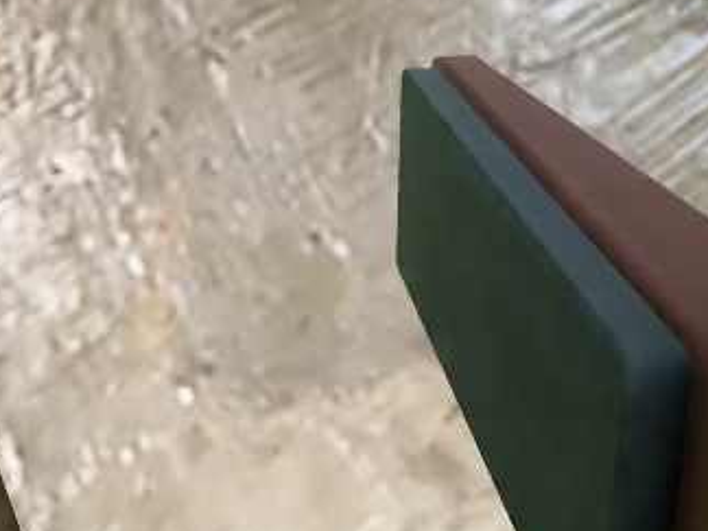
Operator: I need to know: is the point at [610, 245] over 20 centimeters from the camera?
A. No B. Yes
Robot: A. No
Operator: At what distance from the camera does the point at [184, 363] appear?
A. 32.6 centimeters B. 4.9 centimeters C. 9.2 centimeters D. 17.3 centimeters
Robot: A. 32.6 centimeters
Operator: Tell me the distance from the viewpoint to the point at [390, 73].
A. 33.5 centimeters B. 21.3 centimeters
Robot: A. 33.5 centimeters
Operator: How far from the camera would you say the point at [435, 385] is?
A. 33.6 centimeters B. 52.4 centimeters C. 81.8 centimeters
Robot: A. 33.6 centimeters
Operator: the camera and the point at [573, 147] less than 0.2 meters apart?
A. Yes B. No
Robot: A. Yes
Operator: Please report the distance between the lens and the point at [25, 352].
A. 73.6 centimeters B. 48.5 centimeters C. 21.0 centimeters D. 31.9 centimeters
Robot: D. 31.9 centimeters
